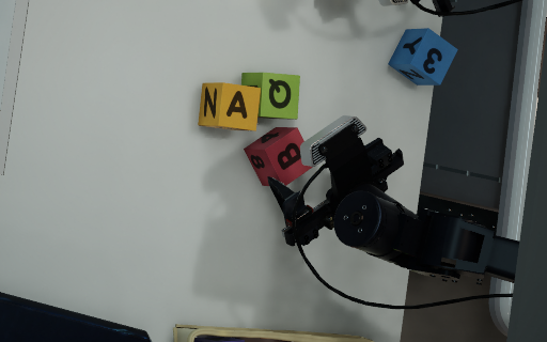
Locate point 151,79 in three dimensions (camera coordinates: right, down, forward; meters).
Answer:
(-0.138, -0.103, 2.432)

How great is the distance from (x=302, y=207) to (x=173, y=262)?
170 mm

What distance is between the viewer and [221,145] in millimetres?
2478

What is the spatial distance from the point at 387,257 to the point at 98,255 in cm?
33.0

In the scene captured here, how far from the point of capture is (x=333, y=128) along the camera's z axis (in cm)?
235.3

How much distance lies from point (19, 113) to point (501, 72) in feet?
2.87

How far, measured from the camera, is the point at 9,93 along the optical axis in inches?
92.40

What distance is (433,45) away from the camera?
2557mm

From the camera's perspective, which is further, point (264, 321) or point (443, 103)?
point (443, 103)

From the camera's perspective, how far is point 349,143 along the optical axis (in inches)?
92.77

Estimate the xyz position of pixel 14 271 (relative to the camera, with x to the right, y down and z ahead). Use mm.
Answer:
(-283, 110, 2357)

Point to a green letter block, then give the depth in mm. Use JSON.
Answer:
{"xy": [271, 97], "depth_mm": 2452}

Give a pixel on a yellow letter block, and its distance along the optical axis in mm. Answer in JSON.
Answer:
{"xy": [236, 104], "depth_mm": 2429}

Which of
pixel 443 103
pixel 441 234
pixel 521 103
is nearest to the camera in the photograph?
pixel 441 234

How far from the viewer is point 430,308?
352.2 cm

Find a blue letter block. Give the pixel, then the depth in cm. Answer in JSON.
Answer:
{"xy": [421, 62], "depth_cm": 254.9}

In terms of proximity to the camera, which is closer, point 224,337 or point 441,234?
point 441,234

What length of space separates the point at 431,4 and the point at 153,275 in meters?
0.49

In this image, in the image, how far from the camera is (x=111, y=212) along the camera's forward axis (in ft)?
7.91

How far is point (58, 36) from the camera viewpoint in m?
2.37
